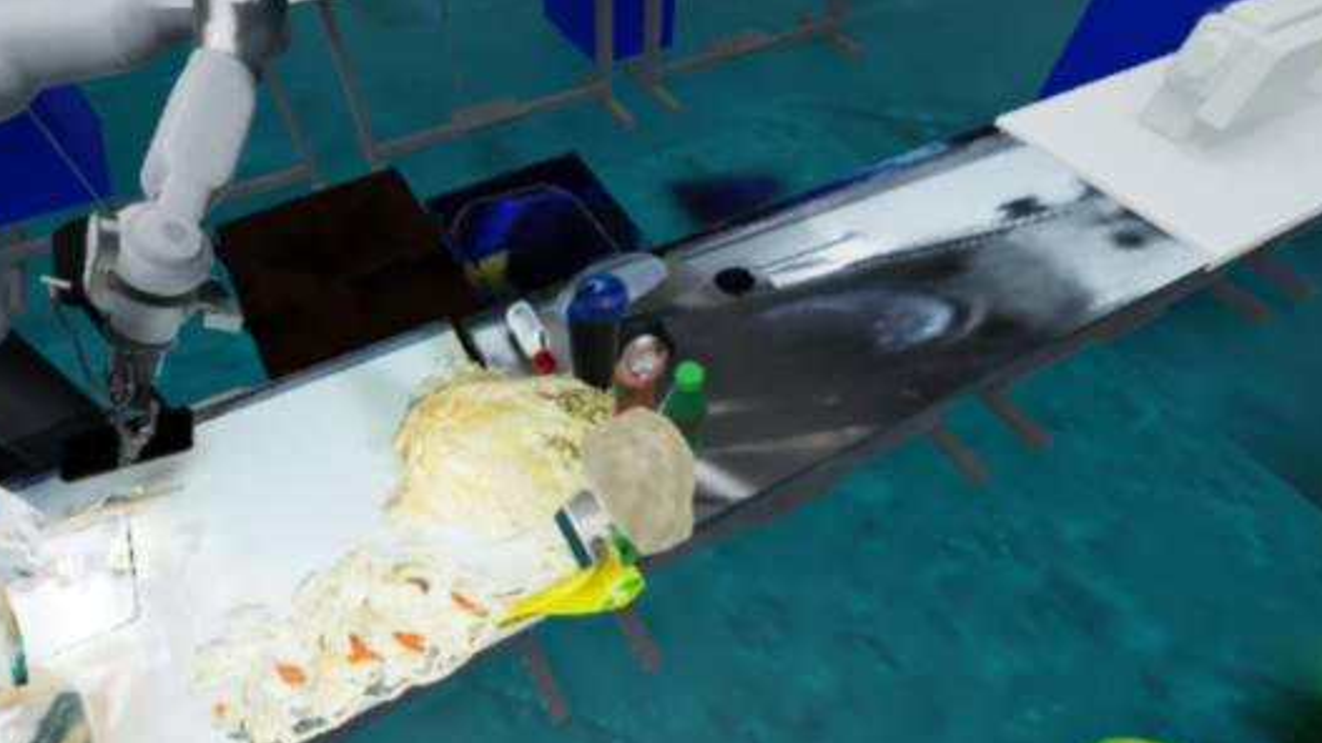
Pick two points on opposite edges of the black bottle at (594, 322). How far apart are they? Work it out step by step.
Actual size ≈ 15.6 cm
Endpoints: (583, 386), (603, 273)
Size in the image = √((603 - 583)² + (386 - 273)²) = 115 px
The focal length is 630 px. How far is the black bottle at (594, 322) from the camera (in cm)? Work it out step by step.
Depth = focal length · actual size / size in the image = 630 · 15.6 / 115 = 85.5 cm
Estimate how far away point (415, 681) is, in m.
0.690
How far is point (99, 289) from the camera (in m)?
0.659
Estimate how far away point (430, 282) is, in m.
1.313
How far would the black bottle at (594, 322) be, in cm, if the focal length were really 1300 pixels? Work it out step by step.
Depth = focal length · actual size / size in the image = 1300 · 15.6 / 115 = 176.3 cm
